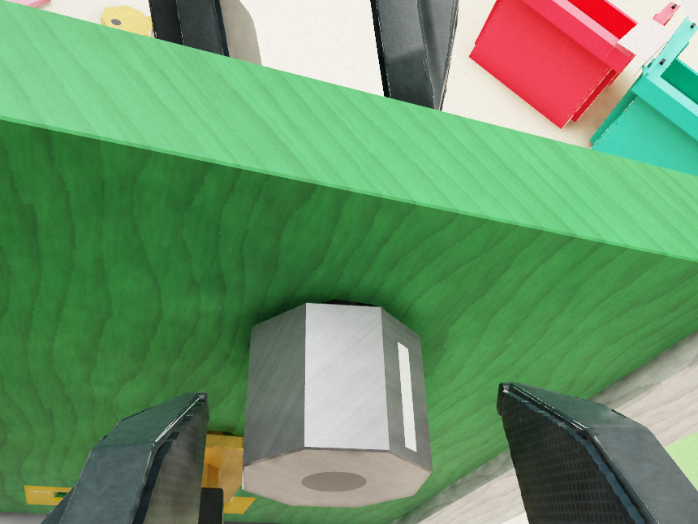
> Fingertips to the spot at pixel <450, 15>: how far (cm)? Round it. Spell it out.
Seven centimetres.
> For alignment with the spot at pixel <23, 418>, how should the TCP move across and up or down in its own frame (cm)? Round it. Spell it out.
Seven centimetres left, two centimetres down.
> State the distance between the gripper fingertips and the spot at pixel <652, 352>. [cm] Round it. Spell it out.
Six centimetres.
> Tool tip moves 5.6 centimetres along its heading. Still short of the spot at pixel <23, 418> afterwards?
Nope.
